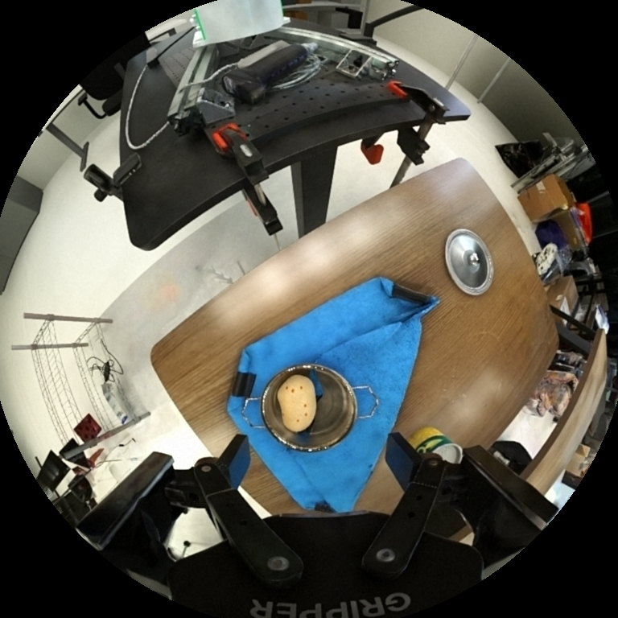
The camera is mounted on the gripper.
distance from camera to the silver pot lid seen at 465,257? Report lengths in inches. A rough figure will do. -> 10 inches
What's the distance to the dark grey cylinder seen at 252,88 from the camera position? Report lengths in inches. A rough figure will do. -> 6 inches
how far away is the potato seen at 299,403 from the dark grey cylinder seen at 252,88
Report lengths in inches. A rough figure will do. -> 14 inches
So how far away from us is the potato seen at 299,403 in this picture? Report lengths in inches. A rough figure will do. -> 8 inches
